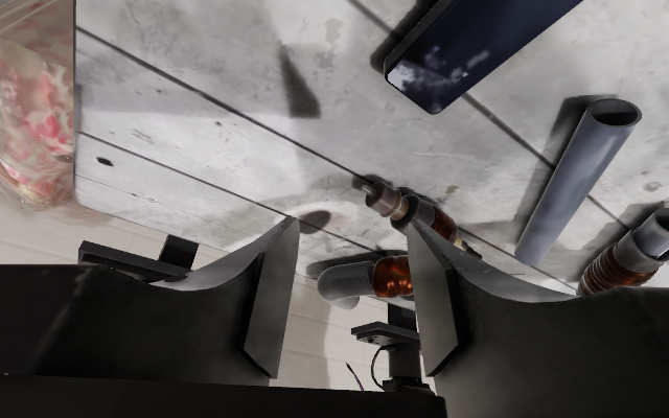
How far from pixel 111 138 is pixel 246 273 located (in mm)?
203

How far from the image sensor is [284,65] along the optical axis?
0.558 ft

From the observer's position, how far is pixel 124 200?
0.289m

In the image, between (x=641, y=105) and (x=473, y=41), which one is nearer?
(x=473, y=41)

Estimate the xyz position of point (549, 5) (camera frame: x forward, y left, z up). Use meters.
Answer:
(0.127, -0.087, 0.082)

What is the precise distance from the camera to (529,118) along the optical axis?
0.619ft

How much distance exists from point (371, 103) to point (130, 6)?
0.425 feet

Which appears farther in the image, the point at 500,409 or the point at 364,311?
the point at 364,311

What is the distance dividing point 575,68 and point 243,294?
0.192m

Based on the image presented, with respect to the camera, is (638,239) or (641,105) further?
(638,239)

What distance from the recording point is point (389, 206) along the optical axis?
232mm

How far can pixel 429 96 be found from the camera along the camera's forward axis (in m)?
0.165

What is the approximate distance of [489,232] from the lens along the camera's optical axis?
0.297 meters

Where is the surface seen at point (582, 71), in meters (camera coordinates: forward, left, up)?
(0.163, -0.129, 0.071)

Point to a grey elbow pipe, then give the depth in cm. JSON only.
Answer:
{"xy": [365, 275], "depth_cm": 33.8}

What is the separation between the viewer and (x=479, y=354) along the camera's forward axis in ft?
0.242

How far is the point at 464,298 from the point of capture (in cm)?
8.1

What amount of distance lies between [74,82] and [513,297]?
245 mm
